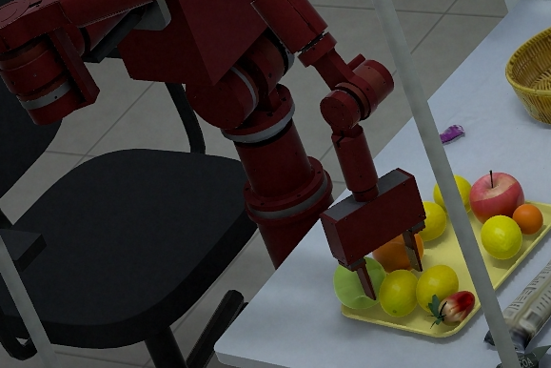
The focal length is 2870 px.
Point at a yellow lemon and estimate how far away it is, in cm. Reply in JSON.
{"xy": [391, 294], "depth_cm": 411.7}
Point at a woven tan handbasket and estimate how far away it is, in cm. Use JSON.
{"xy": [537, 75], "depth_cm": 454.8}
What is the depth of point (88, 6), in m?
3.983
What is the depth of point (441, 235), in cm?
428.7
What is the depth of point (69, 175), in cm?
528.0
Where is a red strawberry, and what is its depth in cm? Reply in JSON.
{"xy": [456, 310], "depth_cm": 406.8}
